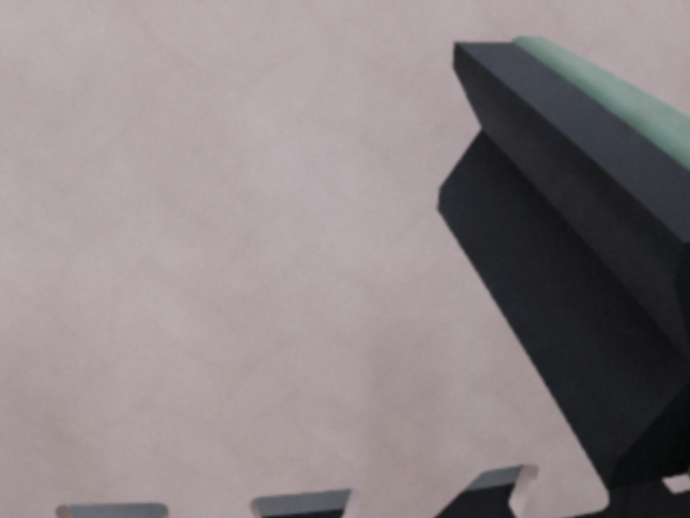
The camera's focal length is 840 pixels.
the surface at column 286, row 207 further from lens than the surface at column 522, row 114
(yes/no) Yes.
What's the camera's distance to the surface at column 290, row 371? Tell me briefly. 186 mm from the camera.
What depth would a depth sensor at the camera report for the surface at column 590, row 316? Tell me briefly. The depth is 70 mm.
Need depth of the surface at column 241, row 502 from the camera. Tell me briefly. Looks like 196 mm.
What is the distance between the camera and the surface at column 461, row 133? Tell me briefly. Depth: 175 mm.
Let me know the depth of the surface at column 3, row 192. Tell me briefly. Estimated at 161 mm.
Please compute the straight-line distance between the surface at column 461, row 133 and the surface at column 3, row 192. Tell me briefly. Around 97 mm.
